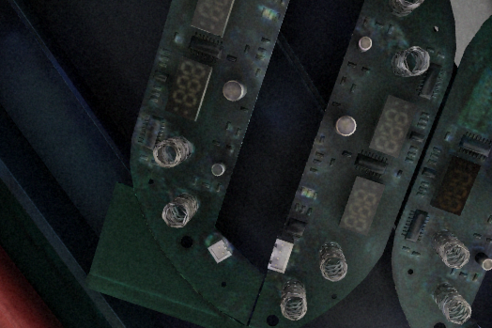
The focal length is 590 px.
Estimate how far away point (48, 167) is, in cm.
23.9
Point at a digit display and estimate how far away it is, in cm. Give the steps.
Location: (190, 84)
Opposite edges: (180, 115), (197, 61)
Apparent size = √((197 − 180)² + (115 − 61)²) = 57 px
Physical size ≈ 1.8 cm
Depth = focal length × physical size ÷ apparent size = 590 × 1.8 ÷ 57 = 18.6 cm
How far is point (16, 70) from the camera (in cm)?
23.2
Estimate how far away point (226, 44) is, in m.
0.198
